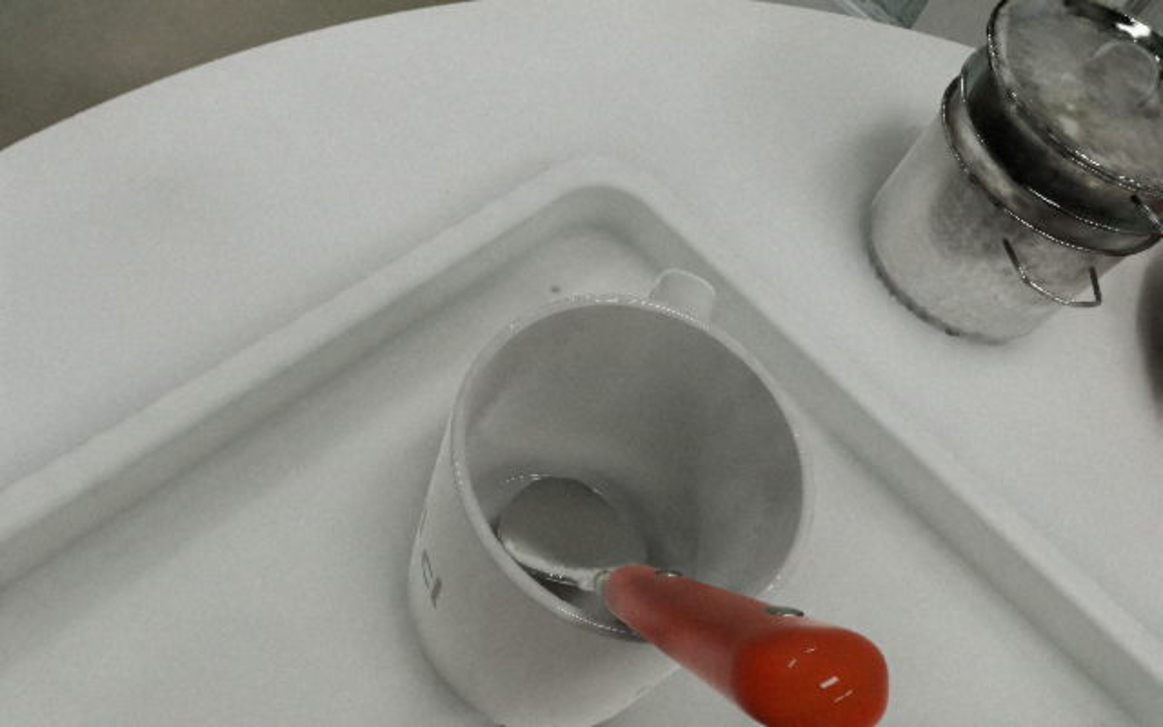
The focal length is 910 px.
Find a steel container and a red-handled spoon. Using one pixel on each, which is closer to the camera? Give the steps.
Steel container: pixel (920, 226), depth ≈ 35.2 cm
Red-handled spoon: pixel (569, 526), depth ≈ 26.8 cm
Compare the depths: 26.8 < 35.2
Closer: red-handled spoon
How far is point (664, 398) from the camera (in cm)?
24.0
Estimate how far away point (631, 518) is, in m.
0.283
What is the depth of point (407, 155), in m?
0.353
